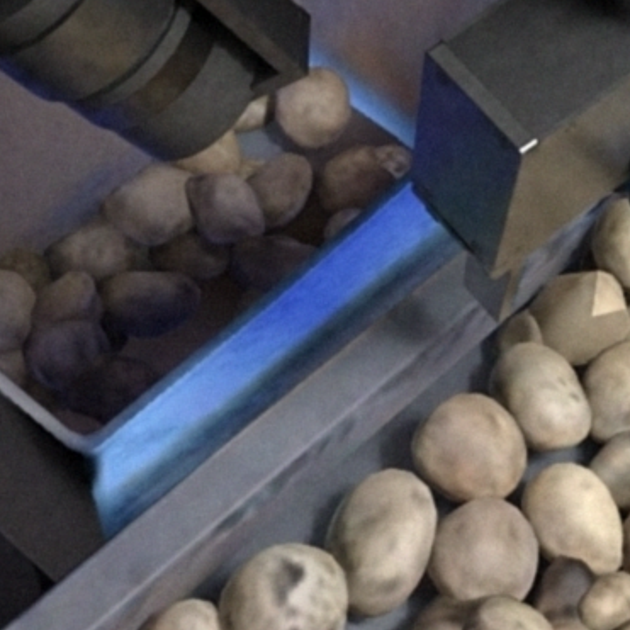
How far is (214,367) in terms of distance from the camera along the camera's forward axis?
1.996 ft

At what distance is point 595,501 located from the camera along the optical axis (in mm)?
593

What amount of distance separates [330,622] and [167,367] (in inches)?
13.82

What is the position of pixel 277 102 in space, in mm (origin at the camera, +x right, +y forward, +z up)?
(-25, 950, 144)

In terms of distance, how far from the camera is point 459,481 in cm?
60.0

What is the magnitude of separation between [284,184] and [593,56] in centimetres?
51.3

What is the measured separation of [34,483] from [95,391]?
16.2cm

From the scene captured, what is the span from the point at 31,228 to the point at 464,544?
42.6cm

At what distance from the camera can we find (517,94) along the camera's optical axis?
0.395 metres

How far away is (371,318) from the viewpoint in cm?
72.7

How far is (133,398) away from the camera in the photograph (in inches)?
32.29

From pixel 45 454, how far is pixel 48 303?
24.7 cm

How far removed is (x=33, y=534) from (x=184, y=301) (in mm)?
180

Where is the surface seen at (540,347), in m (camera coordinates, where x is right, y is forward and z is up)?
(0.104, 0.636, -0.015)

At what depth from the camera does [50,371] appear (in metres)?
0.827

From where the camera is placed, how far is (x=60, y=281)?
84.2 centimetres

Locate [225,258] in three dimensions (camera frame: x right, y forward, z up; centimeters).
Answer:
(-5.7, 88.9, 3.6)

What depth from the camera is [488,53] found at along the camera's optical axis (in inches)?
15.75
